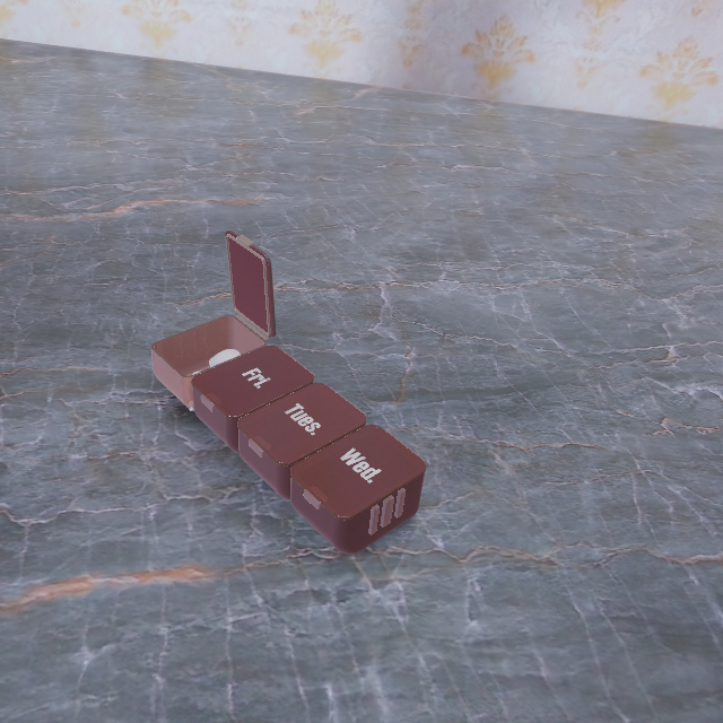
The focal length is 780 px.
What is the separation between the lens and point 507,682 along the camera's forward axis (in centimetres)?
21.9

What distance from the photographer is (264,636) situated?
0.738 feet

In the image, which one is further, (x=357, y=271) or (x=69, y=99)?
(x=69, y=99)

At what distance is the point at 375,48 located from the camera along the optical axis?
0.641 m

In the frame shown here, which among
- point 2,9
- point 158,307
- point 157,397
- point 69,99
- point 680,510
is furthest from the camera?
point 2,9

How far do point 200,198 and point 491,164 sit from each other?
0.201 metres

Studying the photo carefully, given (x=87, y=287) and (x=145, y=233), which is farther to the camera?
(x=145, y=233)

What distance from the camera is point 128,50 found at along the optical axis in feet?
2.202

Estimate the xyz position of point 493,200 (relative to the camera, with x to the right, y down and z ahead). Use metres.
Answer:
(0.081, -0.099, 0.481)

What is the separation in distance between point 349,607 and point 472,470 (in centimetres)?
7.6

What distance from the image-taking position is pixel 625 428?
313 mm

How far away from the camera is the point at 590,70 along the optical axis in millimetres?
627

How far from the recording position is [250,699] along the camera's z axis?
209 millimetres

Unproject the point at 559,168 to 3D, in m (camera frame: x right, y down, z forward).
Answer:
(0.135, -0.131, 0.531)

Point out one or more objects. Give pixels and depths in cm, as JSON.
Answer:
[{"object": "dark red pill organizer", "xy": [357, 478], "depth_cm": 24.6}]

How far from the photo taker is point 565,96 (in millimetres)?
641

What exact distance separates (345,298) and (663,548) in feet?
0.600

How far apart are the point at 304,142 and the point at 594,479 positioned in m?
0.337
